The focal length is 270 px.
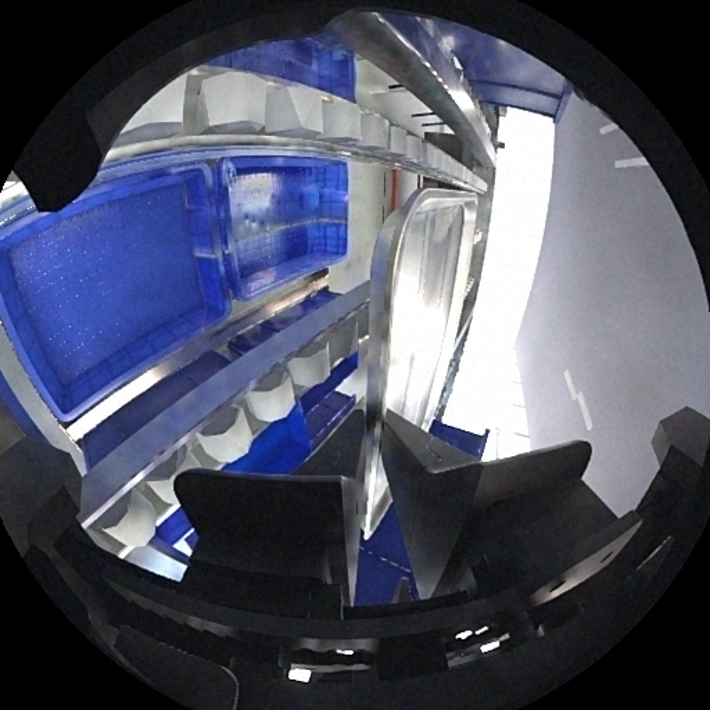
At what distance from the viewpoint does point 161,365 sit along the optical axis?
541 mm

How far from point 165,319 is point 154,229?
218mm

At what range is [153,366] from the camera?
522 millimetres

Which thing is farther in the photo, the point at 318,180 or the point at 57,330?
the point at 318,180

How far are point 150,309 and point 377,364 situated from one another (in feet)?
2.11

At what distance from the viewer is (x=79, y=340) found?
1.152 ft

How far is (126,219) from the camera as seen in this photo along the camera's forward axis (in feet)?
1.20

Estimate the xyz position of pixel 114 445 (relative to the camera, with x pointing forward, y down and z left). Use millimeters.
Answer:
(384, 192, 510)

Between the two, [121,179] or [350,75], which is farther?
[350,75]

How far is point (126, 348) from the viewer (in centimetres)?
45.0

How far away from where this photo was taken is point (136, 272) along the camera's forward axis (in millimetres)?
432

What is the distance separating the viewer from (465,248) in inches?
6.72

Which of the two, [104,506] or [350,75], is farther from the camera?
[350,75]

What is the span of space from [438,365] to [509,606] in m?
0.22

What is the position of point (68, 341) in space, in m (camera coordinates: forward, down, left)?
(0.327, -0.027, 0.592)

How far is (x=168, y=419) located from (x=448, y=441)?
0.55 metres

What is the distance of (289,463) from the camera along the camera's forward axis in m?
0.78

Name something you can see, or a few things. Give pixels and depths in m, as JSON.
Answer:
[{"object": "blue bin", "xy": [158, 293], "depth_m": 0.497}]
